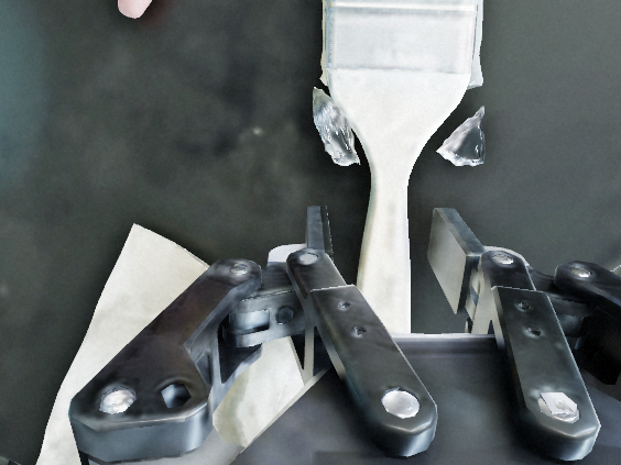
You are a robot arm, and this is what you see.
Q: Measure the straight-line distance from the paintbrush at x=391, y=37 to the spot at pixel x=492, y=213.
A. 0.078 meters B. 0.040 meters
A: A. 0.078 meters
Q: How far is the paintbrush at x=391, y=37 from where the picture was taken?
A. 0.155 meters B. 0.232 meters
A: A. 0.155 meters
Q: Between the spot at pixel x=265, y=354 and the spot at pixel x=231, y=346, which is at greater depth?
A. the spot at pixel x=265, y=354 B. the spot at pixel x=231, y=346
A: A. the spot at pixel x=265, y=354
